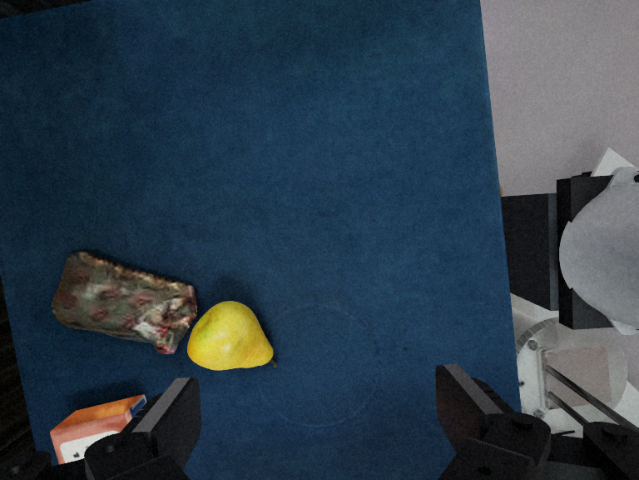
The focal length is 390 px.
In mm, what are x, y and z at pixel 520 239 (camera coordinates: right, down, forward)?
(272, -1, 526)

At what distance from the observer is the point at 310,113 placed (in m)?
0.449

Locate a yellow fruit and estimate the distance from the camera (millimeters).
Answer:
(245, 343), 409 millimeters

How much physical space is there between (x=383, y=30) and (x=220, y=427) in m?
0.508

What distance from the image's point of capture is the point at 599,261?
39.0 centimetres

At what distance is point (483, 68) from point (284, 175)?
258mm

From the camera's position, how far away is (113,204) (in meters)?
0.460

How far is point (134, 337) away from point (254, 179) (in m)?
0.231

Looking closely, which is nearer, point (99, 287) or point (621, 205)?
point (621, 205)

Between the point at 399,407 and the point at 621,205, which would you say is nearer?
the point at 621,205

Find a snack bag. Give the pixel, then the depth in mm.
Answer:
(162,310), 444 mm

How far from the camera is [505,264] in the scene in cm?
46.0

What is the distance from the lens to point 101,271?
0.449 meters

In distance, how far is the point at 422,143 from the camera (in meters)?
0.450

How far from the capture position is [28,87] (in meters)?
0.451

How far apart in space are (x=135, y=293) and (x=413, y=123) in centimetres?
37.5

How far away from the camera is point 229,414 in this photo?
1.572ft

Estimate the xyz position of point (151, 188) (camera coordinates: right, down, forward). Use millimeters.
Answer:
(-197, -60, 458)
